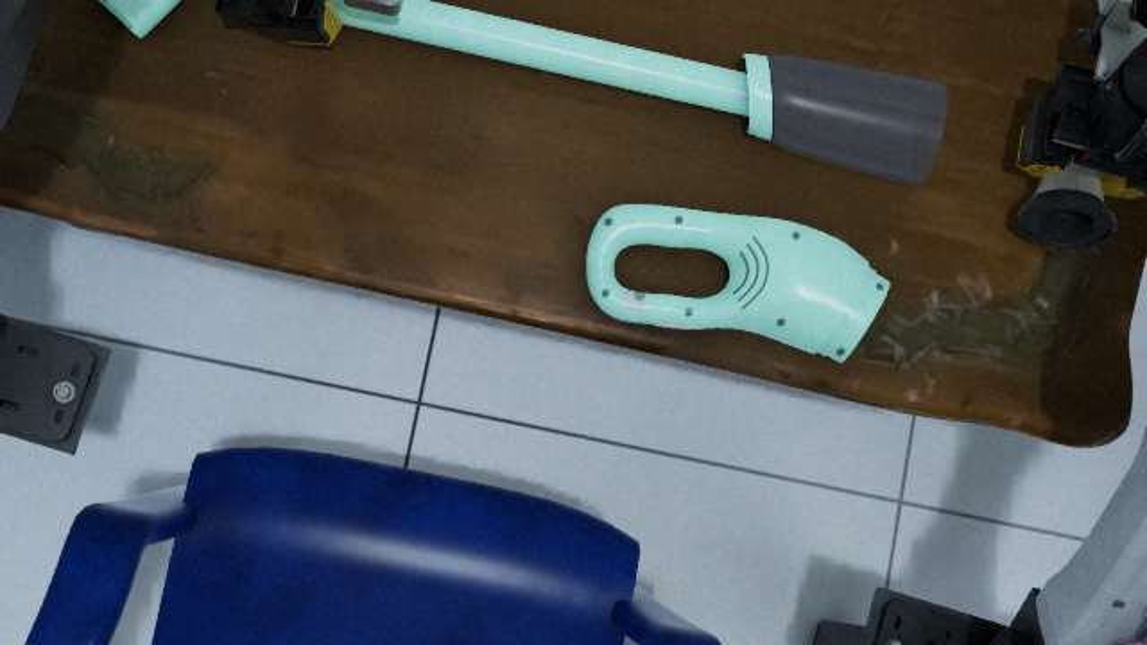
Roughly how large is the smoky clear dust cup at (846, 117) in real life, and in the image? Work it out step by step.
Real span ≈ 14.5 cm
Endpoints: (749, 98), (942, 137)
Apparent span = √((942 − 749)² + (137 − 98)²) = 197 px
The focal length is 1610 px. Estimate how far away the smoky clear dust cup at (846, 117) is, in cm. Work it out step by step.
Depth = focal length × real span ÷ apparent span = 1610 × 14.5 ÷ 197 = 118.5 cm
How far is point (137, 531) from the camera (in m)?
0.988
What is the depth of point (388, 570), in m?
1.180
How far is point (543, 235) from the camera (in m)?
1.221
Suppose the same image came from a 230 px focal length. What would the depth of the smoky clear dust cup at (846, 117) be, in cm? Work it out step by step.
Depth = focal length × real span ÷ apparent span = 230 × 14.5 ÷ 197 = 16.9 cm
